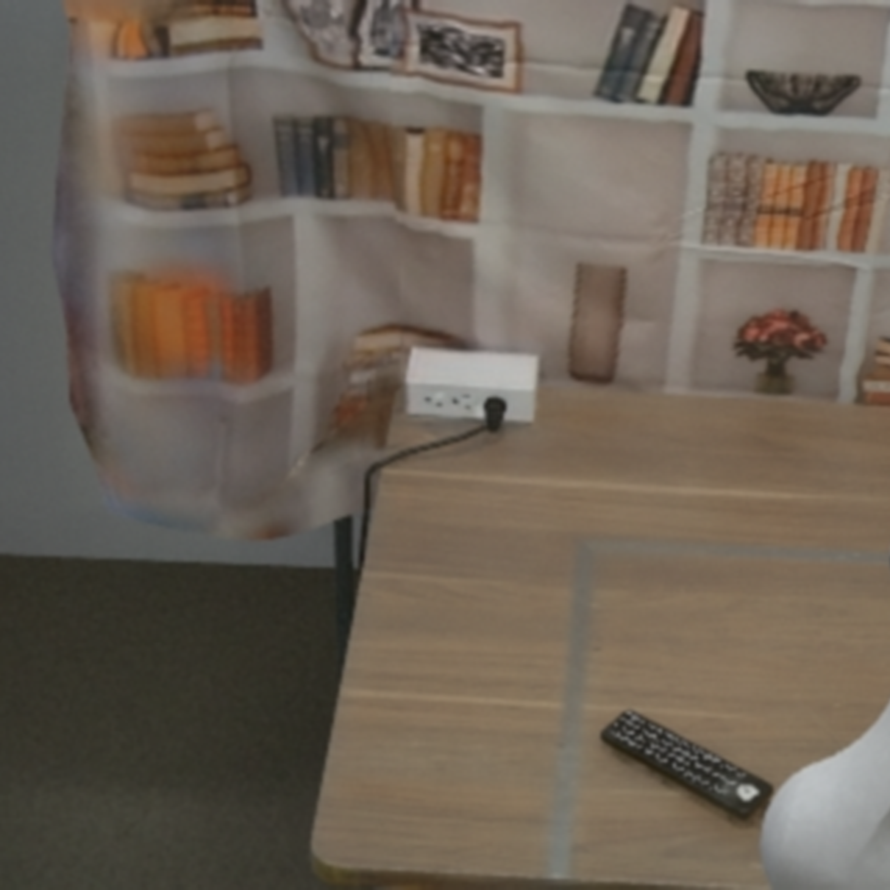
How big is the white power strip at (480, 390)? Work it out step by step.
Actual size ≈ 13.9 cm
Edges: (406, 384), (536, 395)
Size in the image = √((536 − 406)² + (395 − 384)²) = 130 px
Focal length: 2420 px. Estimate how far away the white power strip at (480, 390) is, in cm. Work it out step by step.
Distance = focal length × actual size ÷ size in the image = 2420 × 13.9 ÷ 130 = 258.8 cm
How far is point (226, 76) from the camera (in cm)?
241.9
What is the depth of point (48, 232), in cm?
341.9
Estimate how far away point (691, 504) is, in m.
2.524
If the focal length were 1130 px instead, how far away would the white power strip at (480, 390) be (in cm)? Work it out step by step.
Distance = focal length × actual size ÷ size in the image = 1130 × 13.9 ÷ 130 = 120.8 cm
